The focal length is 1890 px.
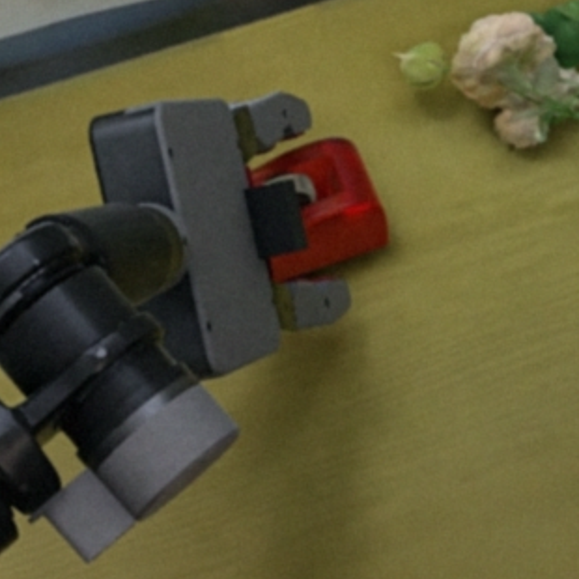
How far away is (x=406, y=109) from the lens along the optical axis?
1320 millimetres

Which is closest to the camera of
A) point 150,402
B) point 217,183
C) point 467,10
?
point 150,402

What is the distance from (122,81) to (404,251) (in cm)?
23.8

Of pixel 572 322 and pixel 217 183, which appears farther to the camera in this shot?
pixel 572 322

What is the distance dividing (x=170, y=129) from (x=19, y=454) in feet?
0.818

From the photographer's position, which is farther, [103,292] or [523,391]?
[523,391]

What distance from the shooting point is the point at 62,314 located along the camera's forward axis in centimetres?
78.3

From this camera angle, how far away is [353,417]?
122.3 centimetres

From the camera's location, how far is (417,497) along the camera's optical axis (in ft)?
3.930

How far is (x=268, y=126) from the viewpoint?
111.8cm

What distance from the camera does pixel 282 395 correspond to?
1231 mm

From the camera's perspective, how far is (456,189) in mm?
1292

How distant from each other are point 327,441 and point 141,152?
1.065 ft

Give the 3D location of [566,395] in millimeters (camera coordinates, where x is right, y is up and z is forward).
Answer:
(181, -69, 1225)

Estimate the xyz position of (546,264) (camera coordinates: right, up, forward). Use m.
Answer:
(0.173, 0.017, 1.266)

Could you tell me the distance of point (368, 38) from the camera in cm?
134.6

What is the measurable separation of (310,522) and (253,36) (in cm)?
36.5
